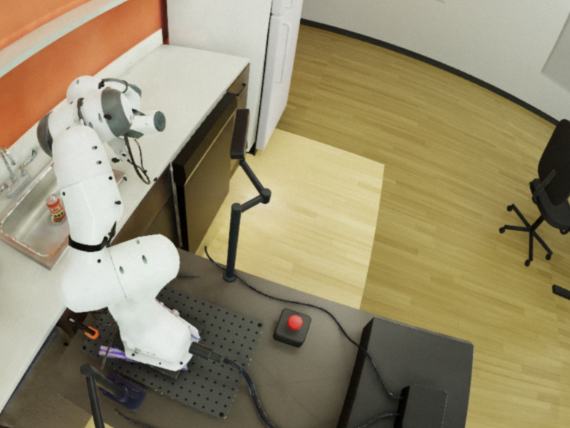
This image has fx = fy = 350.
please estimate depth for the spot at column 226, row 82 About 1.74 metres
How much further from the lens than the spot at column 244, row 138 is the spot at column 289, row 208? About 1.62 metres
What's the z-distance of the spot at column 295, row 195 from the camera? About 2.49 metres
What is the depth value of the spot at column 297, row 177? About 2.61 metres
Between the spot at column 272, row 80 and the spot at column 67, row 107, what's closest to the camera? The spot at column 67, row 107
